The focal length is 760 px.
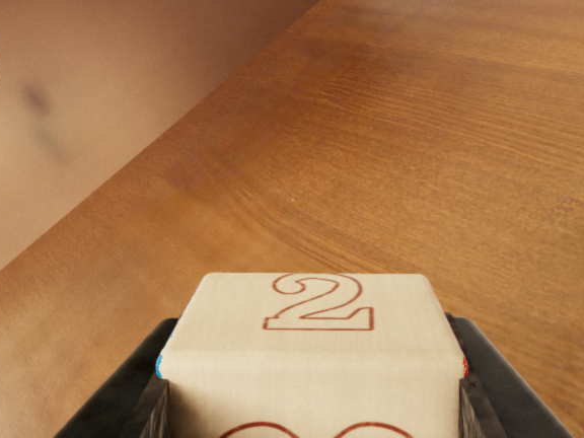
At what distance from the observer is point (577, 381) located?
416mm

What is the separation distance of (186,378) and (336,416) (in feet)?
0.048

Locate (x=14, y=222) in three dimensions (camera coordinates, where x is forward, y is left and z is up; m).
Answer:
(0.912, 0.326, -0.004)

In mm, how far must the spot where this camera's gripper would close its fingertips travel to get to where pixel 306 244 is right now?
549

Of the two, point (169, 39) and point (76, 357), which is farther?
point (169, 39)

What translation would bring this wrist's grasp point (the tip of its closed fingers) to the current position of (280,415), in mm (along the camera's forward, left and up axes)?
(-21, 4, -2)

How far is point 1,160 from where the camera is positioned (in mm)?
887

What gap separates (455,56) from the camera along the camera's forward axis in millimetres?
757

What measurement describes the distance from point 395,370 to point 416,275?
2.9 centimetres

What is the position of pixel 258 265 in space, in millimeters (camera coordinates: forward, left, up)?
(657, 29, -40)

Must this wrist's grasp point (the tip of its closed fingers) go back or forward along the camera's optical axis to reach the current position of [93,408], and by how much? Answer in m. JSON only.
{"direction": "back", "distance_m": 0.025}

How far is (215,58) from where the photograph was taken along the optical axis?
1001 millimetres

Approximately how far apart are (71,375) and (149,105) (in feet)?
1.331

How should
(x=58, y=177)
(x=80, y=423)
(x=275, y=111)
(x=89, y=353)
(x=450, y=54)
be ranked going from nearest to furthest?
(x=80, y=423)
(x=89, y=353)
(x=450, y=54)
(x=275, y=111)
(x=58, y=177)

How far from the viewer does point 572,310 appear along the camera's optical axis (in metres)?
0.454

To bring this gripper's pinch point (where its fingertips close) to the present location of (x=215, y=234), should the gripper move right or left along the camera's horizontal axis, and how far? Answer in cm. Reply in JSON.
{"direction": "left", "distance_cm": 7.6}

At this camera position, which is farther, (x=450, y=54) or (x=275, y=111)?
(x=275, y=111)

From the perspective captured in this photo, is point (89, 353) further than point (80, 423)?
Yes

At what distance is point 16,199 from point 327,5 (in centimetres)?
47.5

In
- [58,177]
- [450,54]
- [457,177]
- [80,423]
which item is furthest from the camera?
[58,177]

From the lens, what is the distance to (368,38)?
89.2cm

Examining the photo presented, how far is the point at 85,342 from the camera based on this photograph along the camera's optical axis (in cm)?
70.2

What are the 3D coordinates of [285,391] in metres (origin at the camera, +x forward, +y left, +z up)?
(0.073, 0.001, -0.016)

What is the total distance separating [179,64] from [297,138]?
26.1 centimetres

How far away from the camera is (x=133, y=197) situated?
2.902 ft

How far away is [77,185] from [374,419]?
2.991ft

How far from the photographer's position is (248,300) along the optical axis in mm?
89
